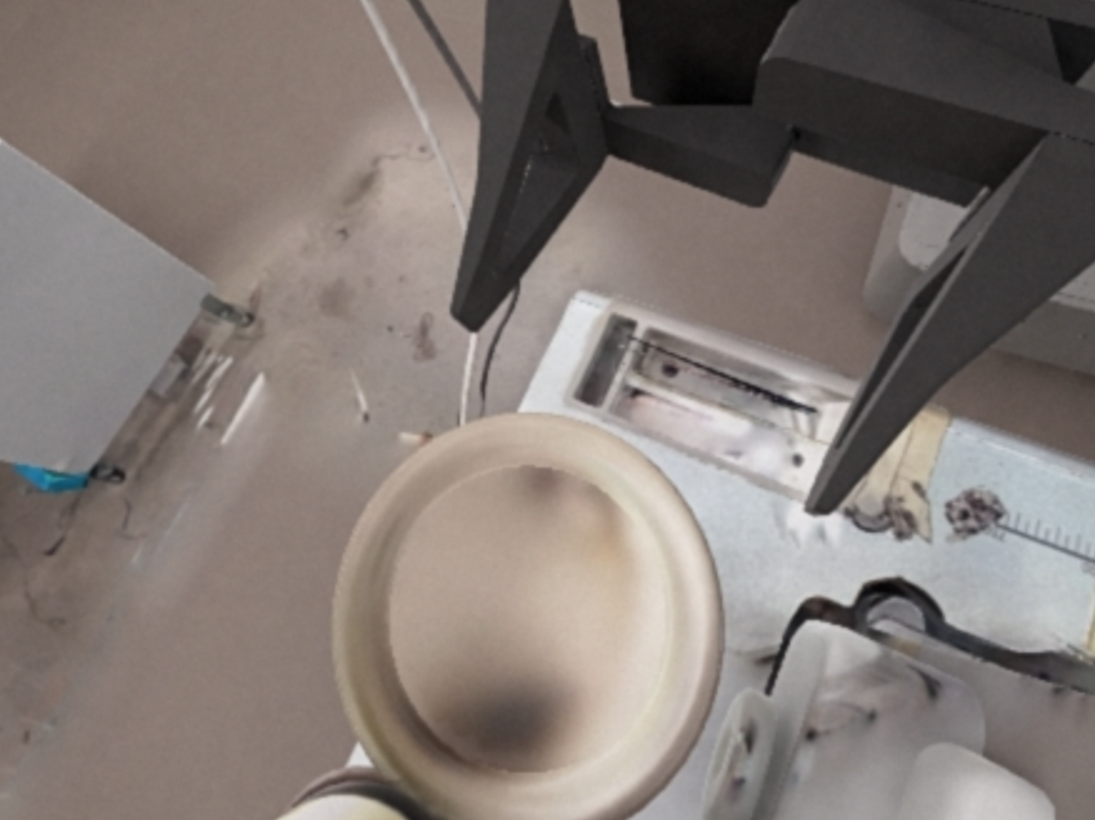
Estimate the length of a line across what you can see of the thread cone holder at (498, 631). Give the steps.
Actual size ≈ 12.6 cm
Edge pixels: (332, 631), (725, 631)
Apparent size = 725 - 332 = 393 px
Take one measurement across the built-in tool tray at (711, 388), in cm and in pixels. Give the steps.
Actual size ≈ 9.2 cm
Edge pixels: (684, 454), (733, 335)
Apparent size = sqrt((733 - 684)^2 + (454 - 335)^2) = 129 px
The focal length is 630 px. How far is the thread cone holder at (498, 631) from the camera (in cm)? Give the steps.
Depth = focal length * actual size / apparent size = 630 * 12.6 / 393 = 20.2 cm
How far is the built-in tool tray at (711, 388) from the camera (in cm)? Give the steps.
Depth = focal length * actual size / apparent size = 630 * 9.2 / 129 = 44.9 cm
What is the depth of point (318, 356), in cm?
138.7
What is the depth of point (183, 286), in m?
1.309
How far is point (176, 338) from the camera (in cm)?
134.1
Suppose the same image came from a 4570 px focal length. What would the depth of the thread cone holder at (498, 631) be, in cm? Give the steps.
Depth = focal length * actual size / apparent size = 4570 * 12.6 / 393 = 146.5 cm
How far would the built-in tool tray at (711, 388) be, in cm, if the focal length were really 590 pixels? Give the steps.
Depth = focal length * actual size / apparent size = 590 * 9.2 / 129 = 42.1 cm
